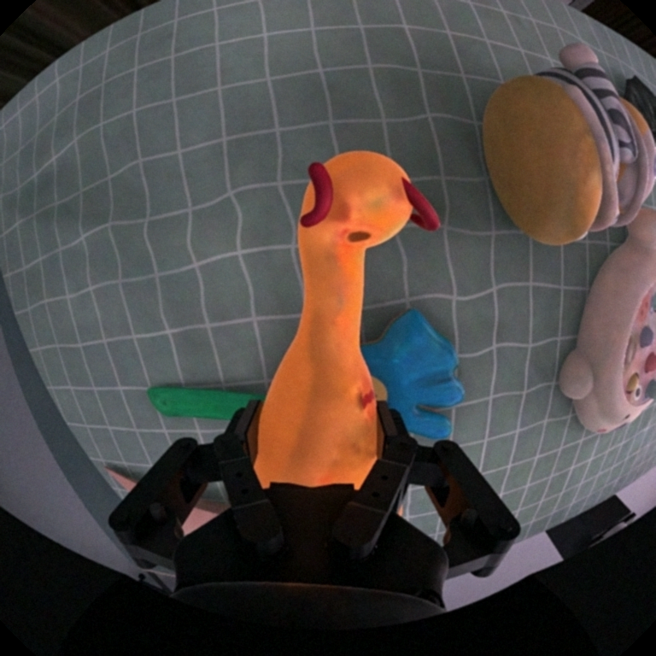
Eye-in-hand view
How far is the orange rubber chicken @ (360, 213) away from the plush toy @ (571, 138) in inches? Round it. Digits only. 5
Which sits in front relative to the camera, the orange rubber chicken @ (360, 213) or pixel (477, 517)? pixel (477, 517)
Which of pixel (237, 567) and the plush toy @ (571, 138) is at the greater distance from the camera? plush toy @ (571, 138)
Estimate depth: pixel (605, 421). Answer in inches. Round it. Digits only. 9
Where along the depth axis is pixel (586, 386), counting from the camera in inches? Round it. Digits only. 8
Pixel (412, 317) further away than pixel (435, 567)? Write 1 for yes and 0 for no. 1
